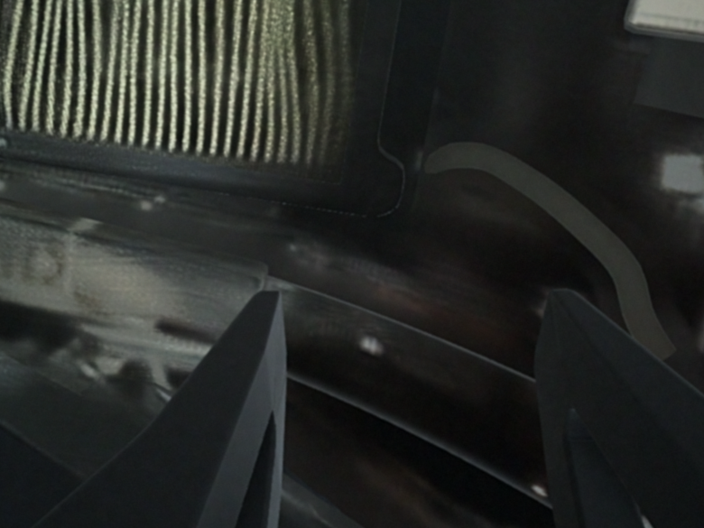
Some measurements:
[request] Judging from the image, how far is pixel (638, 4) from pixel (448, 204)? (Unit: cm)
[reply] Roughly 12.2 centimetres.
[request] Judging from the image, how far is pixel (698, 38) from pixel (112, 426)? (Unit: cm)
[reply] Roughly 19.3 centimetres.
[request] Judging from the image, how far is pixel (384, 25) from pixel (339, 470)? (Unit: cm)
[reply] Roughly 15.4 centimetres.
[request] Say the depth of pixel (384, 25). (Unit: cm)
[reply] Pixel (384, 25) sits about 23.3 centimetres away.
